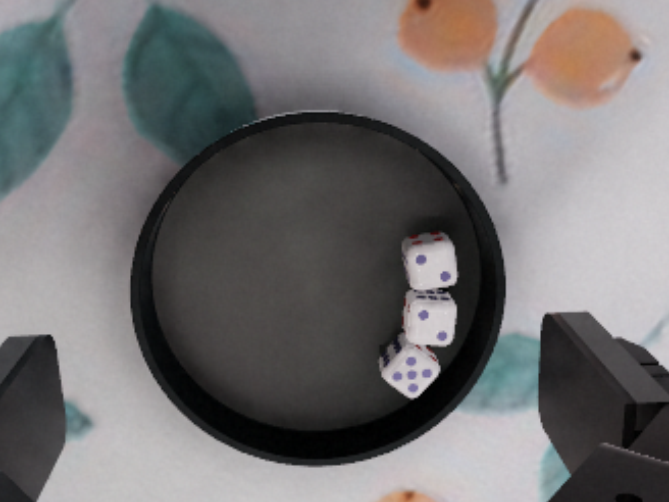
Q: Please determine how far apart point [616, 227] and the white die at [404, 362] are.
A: 6.0 centimeters
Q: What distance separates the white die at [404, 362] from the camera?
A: 19.2 centimeters
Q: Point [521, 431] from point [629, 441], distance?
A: 10.6 centimeters
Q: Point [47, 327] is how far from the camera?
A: 20.0 centimeters
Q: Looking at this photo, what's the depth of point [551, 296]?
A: 20.6 centimeters
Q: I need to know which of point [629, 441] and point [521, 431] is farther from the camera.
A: point [521, 431]
